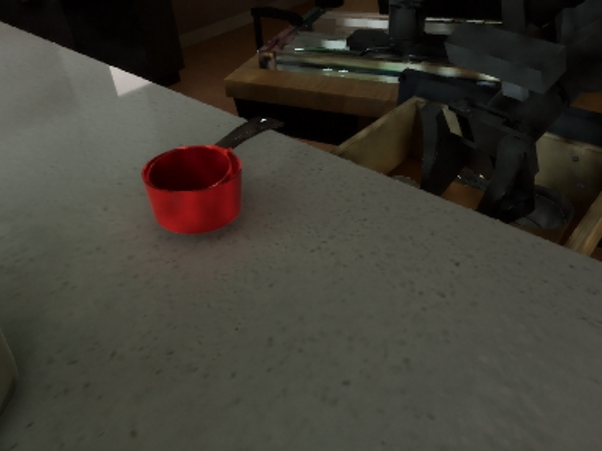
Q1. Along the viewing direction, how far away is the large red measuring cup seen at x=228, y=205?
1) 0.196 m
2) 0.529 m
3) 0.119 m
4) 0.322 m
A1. 4)

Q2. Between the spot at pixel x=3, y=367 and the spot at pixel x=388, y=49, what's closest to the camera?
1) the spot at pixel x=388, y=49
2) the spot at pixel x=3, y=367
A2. 2)

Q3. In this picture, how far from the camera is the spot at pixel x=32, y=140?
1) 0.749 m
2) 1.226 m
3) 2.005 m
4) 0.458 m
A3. 4)

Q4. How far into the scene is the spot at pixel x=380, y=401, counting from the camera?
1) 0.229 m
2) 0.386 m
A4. 1)

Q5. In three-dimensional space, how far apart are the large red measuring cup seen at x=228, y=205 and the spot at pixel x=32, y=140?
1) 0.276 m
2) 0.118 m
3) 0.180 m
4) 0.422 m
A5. 1)

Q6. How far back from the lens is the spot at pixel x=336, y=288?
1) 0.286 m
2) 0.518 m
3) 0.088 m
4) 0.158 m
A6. 1)

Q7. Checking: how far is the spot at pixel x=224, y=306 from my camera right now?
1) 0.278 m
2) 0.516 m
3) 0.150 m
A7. 1)

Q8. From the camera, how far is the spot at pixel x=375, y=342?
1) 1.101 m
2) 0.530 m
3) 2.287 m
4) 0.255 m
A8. 4)

